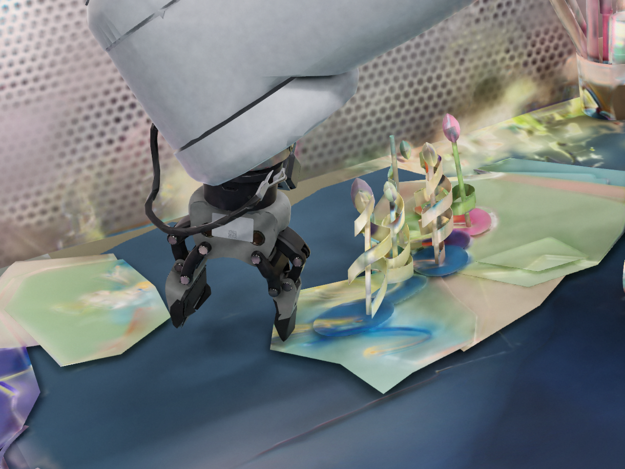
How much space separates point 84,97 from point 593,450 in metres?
0.58

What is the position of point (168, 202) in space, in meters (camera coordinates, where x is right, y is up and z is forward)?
(-0.140, 0.031, 1.289)

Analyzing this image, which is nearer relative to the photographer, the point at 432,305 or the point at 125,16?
the point at 125,16

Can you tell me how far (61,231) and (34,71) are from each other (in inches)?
6.28

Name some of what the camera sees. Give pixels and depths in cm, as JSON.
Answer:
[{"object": "paper tree", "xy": [439, 259], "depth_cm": 113.6}]

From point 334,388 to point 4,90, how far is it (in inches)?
16.57

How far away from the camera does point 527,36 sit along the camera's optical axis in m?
1.40

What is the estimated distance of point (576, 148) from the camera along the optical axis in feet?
4.40

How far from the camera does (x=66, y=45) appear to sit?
3.920 ft

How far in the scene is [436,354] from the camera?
3.344 ft

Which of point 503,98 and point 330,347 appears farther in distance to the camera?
point 503,98

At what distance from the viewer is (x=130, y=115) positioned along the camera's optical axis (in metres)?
1.25

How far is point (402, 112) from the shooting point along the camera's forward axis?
1361 millimetres

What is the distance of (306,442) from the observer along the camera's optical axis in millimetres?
950

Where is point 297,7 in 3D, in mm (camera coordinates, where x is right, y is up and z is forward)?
(-6, 99, 578)

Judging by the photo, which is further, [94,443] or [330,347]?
[330,347]

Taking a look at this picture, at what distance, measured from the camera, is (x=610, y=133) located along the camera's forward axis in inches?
53.78

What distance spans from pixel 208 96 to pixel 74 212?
0.67 m
